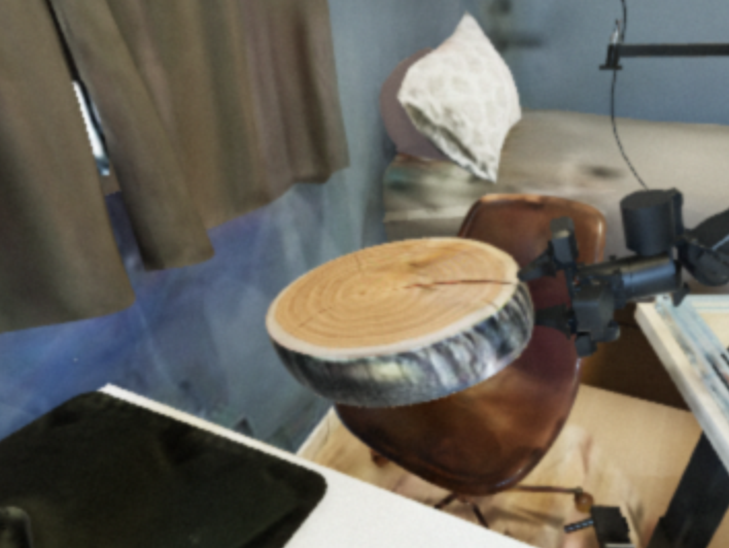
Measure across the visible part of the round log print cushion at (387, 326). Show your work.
True size ≈ 32.6 cm
Endpoints: (278, 354), (529, 291)
Size in pixels = √((529 - 278)² + (354 - 291)²) = 259 px
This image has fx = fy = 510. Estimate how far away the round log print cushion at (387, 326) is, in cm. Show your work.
Depth = focal length · true size / size in pixels = 510 · 32.6 / 259 = 64.2 cm
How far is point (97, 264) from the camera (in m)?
0.687
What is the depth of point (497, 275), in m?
0.674
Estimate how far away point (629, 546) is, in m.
1.273
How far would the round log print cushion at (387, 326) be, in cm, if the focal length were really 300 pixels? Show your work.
Depth = focal length · true size / size in pixels = 300 · 32.6 / 259 = 37.8 cm
